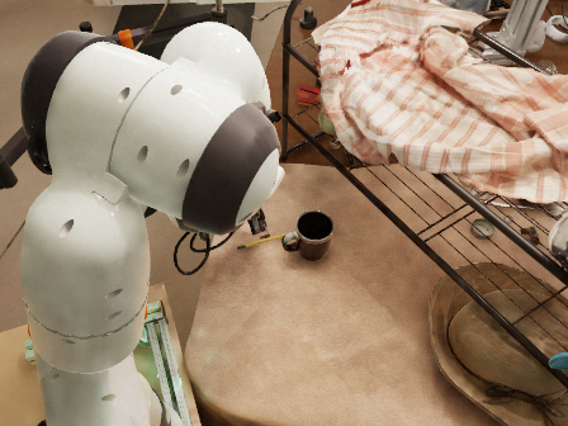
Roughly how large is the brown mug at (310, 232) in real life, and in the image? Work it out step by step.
Physical span ≈ 10.1 cm
Endpoints: (300, 254), (321, 211)
Span in the image = sqrt((321 - 300)^2 + (254 - 211)^2) = 48 px
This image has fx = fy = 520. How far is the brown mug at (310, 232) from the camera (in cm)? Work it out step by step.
Depth = focal length * physical span / span in the image = 520 * 10.1 / 48 = 109.4 cm
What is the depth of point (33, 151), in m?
0.41
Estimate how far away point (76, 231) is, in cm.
37.6
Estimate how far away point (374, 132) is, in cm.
84.3
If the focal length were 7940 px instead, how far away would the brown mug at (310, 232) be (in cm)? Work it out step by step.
Depth = focal length * physical span / span in the image = 7940 * 10.1 / 48 = 1670.7 cm
